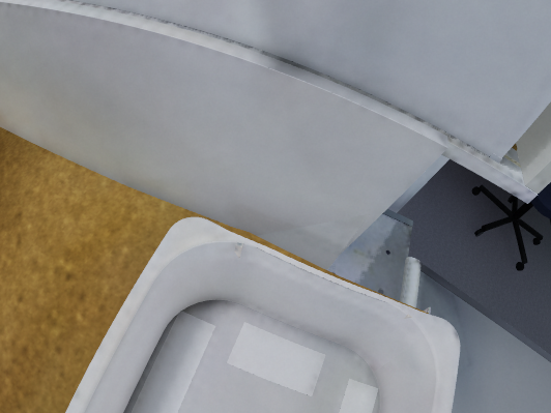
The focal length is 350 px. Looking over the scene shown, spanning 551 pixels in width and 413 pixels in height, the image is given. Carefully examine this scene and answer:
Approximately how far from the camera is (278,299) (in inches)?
13.71

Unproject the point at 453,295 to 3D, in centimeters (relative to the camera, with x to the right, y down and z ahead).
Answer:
(37.4, 18.6, 66.3)

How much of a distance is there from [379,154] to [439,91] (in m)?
0.069

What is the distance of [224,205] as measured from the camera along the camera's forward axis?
401 mm

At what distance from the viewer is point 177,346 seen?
0.334 meters

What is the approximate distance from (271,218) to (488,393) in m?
0.573

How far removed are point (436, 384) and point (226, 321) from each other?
222 mm

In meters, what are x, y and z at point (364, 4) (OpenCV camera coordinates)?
(0.055, -0.132, 0.198)

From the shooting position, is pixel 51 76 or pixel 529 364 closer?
pixel 51 76

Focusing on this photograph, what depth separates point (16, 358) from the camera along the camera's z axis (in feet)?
0.926

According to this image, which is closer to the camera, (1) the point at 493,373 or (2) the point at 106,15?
(2) the point at 106,15

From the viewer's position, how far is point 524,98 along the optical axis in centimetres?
19.7

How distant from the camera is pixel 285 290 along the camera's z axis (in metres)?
0.335

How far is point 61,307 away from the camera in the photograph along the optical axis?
0.329 meters

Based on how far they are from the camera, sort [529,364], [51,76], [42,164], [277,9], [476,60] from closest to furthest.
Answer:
[476,60] < [277,9] < [51,76] < [42,164] < [529,364]

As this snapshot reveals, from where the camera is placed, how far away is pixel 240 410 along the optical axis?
30.7 centimetres

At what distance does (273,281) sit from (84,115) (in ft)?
0.914

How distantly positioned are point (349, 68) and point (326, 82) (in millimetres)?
19

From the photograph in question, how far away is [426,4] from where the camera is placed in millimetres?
182

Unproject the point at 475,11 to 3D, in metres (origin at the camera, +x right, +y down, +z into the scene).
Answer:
(0.122, -0.124, 0.172)

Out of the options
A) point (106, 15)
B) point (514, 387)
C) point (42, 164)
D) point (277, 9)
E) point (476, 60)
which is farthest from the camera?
point (514, 387)

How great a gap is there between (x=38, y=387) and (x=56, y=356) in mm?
40

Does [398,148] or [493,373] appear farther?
[493,373]
